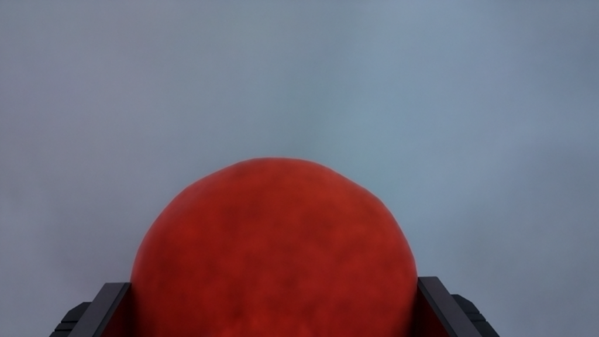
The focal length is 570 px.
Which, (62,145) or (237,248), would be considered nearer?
(237,248)

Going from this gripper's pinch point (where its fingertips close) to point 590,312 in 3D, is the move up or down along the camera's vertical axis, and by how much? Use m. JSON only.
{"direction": "down", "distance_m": 0.038}

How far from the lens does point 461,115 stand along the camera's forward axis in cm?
27.4

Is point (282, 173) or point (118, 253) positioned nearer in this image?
point (282, 173)

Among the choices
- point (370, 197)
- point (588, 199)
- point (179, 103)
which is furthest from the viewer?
point (588, 199)

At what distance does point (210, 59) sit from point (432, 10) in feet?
0.348

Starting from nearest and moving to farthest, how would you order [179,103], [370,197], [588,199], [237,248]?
[237,248] → [370,197] → [179,103] → [588,199]

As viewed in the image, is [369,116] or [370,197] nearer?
[370,197]

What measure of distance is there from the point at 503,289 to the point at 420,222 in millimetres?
59

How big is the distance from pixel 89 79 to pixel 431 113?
162mm

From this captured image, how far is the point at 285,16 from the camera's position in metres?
0.261

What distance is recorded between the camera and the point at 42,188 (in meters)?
0.269

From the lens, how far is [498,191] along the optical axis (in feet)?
0.928

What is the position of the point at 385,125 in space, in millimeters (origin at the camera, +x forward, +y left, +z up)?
(273, -41, 21)

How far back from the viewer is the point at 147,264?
0.139 metres

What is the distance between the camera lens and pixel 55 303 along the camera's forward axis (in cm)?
28.1

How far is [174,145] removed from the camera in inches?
10.59

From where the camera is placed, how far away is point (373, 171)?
0.277 meters

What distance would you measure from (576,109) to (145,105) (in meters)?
0.208

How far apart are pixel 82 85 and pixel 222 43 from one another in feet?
0.221

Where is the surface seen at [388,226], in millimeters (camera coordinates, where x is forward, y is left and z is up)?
(142, -22, -15)

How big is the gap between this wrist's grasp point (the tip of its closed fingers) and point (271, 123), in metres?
0.131

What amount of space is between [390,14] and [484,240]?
0.402ft

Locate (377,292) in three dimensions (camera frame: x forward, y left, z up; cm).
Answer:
(13.1, -1.8, -2.9)

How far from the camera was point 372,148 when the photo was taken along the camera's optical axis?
0.902 feet

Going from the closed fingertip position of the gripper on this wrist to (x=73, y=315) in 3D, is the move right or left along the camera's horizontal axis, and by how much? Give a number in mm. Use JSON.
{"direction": "left", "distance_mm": 47}

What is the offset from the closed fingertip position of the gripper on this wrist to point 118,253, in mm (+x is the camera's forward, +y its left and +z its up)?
(124, 82, -3)
